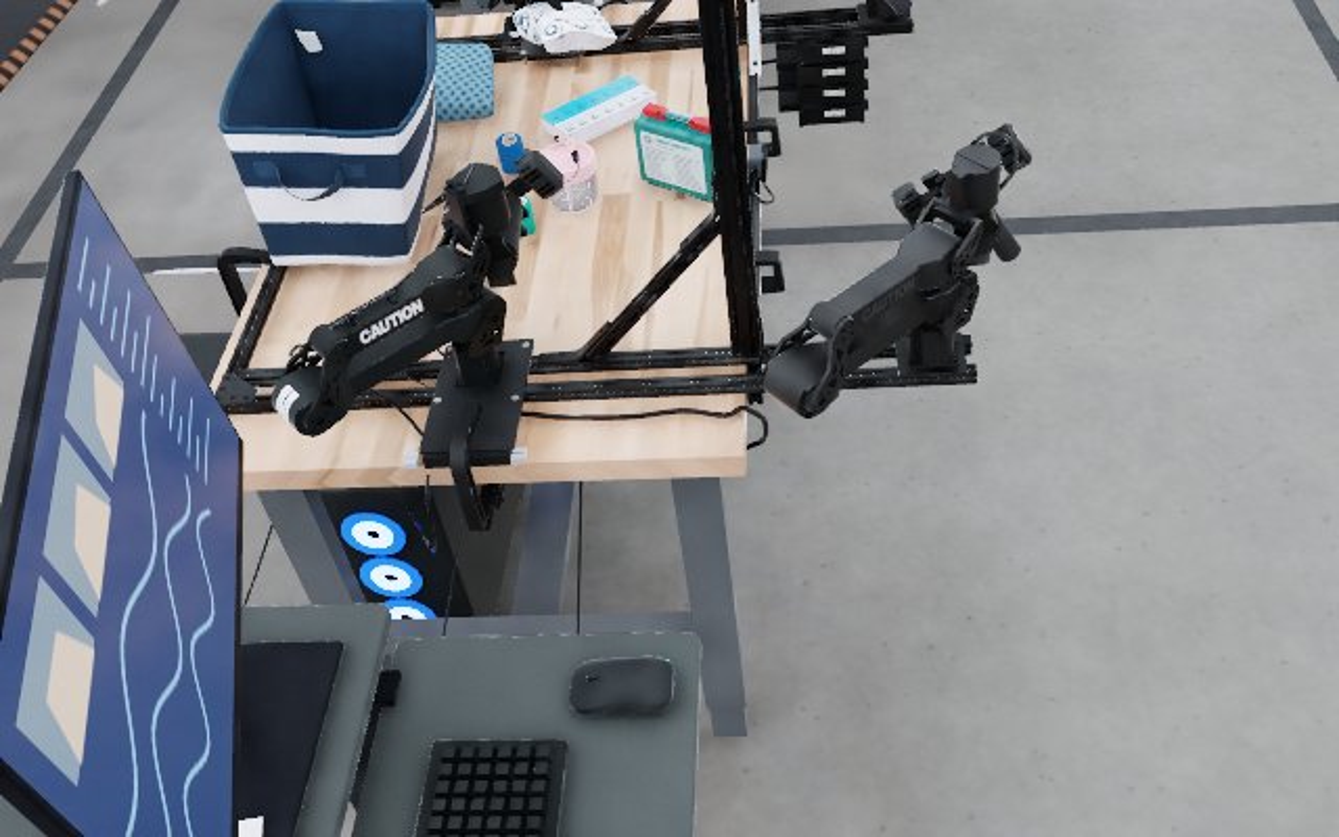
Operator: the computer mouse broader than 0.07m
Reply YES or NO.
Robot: NO
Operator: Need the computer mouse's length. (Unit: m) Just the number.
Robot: 0.1
